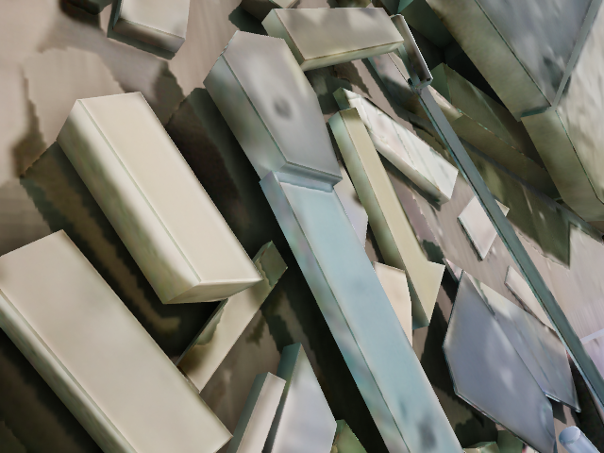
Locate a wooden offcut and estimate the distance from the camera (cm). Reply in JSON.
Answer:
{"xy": [189, 267], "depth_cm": 14.2}

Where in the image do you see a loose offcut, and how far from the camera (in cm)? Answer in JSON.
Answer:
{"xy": [384, 212], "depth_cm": 23.5}

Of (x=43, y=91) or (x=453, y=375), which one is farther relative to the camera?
(x=453, y=375)

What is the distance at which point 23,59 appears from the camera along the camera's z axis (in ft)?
0.53

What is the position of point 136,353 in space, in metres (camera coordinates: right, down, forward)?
(-0.044, 0.034, 0.130)

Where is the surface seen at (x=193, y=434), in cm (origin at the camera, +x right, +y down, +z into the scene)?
(-2.9, 5.5, 13.1)

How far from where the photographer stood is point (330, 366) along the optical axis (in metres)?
0.20

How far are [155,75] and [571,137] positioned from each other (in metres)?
0.26

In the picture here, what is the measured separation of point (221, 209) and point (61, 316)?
0.08 meters

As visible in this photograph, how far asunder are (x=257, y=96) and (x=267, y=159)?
2.3 centimetres

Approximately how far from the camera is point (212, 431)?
0.13m

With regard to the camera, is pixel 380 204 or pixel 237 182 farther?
pixel 380 204

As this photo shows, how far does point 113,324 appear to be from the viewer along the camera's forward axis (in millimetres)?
129

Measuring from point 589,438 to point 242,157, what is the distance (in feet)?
0.88

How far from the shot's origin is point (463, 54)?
0.35 metres

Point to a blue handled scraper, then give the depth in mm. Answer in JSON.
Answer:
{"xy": [500, 388], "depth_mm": 225}

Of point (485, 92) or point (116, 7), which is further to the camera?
point (485, 92)

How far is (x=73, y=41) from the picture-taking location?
17.5cm

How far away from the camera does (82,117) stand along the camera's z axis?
143 millimetres

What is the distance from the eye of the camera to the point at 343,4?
0.29 metres
